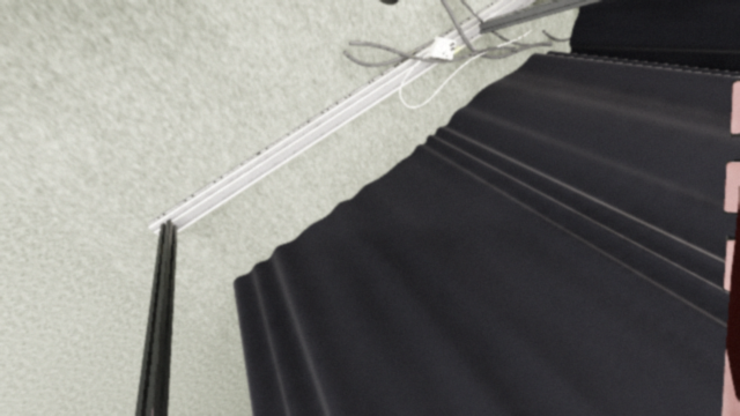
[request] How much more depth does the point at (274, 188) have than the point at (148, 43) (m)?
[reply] 0.36 meters
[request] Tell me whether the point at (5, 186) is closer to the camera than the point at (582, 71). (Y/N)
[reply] Y
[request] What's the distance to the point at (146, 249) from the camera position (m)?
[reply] 1.28 meters
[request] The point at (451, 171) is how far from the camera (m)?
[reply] 1.35 meters
